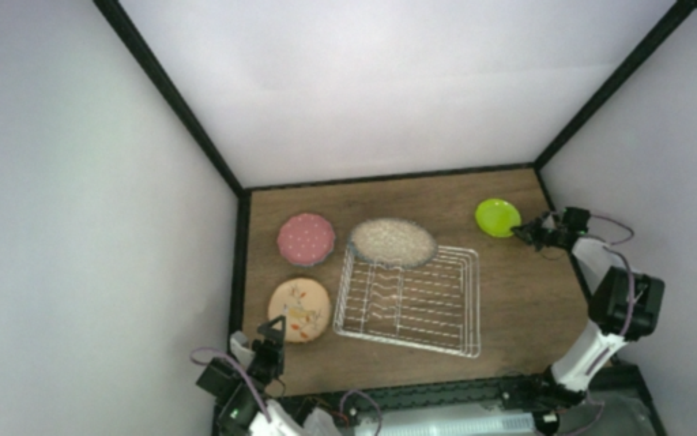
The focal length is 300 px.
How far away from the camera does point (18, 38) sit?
423mm

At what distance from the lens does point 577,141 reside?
40.82 inches

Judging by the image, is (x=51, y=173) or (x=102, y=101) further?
(x=102, y=101)

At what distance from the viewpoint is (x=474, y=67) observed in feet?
2.621

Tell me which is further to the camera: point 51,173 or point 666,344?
point 666,344

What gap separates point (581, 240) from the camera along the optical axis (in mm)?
792

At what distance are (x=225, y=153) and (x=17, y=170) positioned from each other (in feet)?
2.087

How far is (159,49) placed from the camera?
68.5cm

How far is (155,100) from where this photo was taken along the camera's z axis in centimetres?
73.3

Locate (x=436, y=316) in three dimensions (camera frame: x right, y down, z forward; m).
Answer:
(0.279, 0.314, 0.968)

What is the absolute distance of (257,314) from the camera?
98.7cm

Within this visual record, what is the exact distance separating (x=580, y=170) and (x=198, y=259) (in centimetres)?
126.2

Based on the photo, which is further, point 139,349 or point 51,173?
point 139,349

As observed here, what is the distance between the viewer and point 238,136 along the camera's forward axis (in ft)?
3.140

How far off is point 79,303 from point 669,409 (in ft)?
4.511

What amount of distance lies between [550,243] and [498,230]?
0.171 metres

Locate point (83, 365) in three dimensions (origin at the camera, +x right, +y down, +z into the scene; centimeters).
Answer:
(-41.4, 23.1, 47.6)
